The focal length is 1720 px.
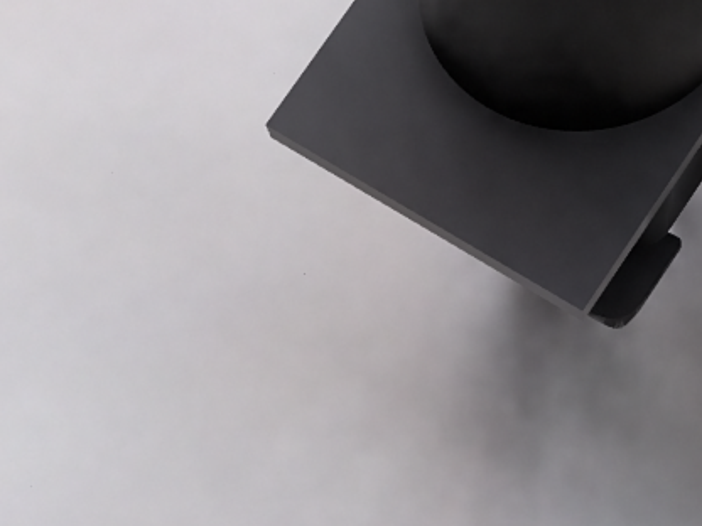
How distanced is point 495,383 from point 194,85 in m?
0.11

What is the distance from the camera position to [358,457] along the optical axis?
1.266ft

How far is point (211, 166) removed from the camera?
41.6 cm

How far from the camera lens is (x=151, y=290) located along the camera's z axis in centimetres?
40.7

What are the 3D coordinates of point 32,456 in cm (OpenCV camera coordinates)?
(-7.4, 4.5, 39.7)

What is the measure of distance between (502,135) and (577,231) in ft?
0.07

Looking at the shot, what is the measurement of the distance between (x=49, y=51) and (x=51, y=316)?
0.07 m

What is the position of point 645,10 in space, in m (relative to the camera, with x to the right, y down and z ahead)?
(0.043, -0.037, 0.257)

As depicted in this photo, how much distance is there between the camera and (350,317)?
398 millimetres

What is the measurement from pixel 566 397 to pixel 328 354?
0.180 feet

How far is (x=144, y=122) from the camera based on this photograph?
16.62 inches

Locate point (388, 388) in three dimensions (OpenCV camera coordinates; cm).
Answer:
(0.9, 2.9, 39.0)

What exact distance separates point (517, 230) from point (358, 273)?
11.3cm

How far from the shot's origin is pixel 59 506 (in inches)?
15.43

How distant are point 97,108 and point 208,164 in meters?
0.03

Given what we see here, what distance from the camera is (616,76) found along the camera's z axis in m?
0.28

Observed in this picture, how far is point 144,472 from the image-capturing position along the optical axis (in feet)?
1.29

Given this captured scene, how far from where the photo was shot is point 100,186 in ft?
1.37
